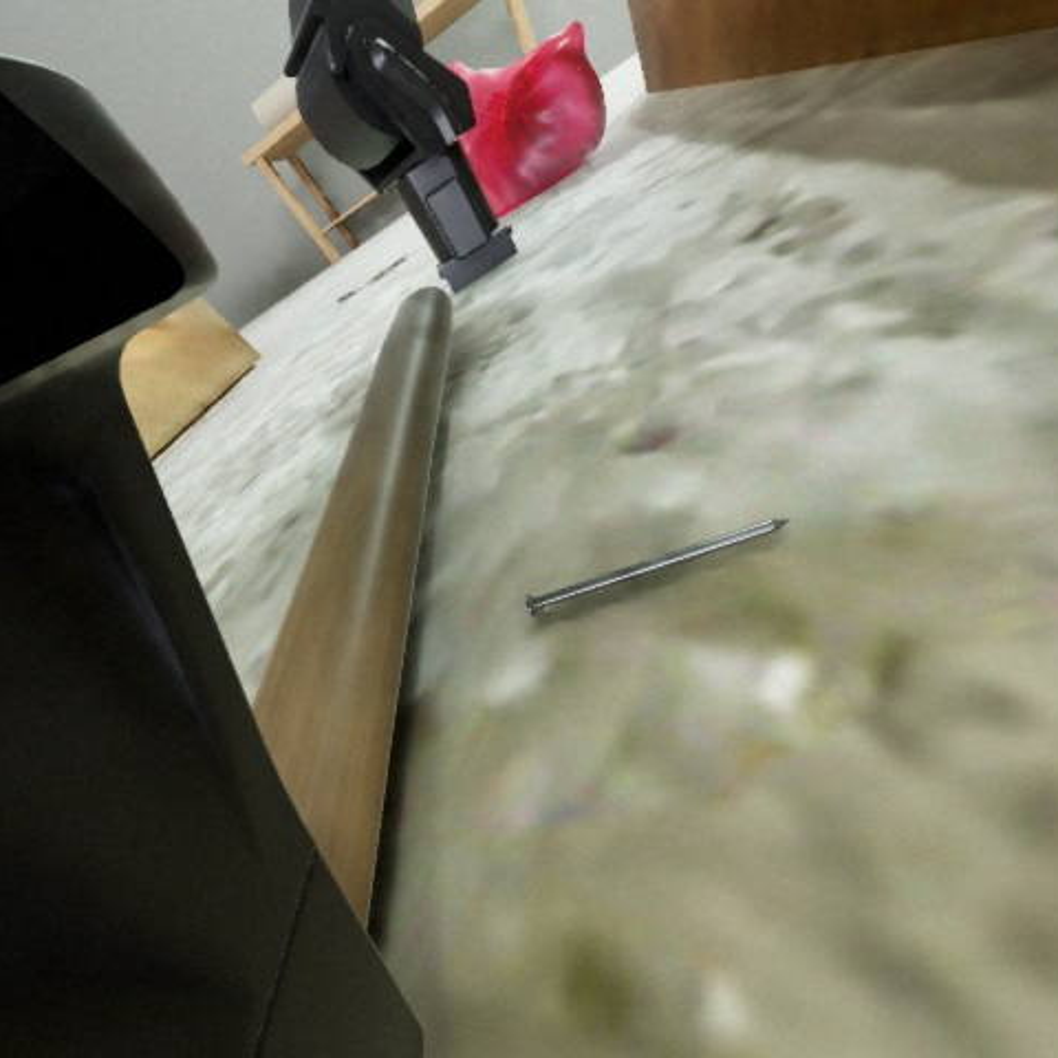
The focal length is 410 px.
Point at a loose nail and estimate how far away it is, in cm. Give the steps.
Pixel: (534, 602)
Edges: (527, 607), (781, 518)
Size in pixels = √((781 - 527)² + (607 - 518)²) = 269 px
Physical size ≈ 4.9 cm
Distance from the camera = focal length × physical size / size in pixels = 410 × 4.9 / 269 = 7.5 cm
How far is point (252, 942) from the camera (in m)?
0.026
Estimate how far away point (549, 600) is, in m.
0.080
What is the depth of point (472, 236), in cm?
29.8
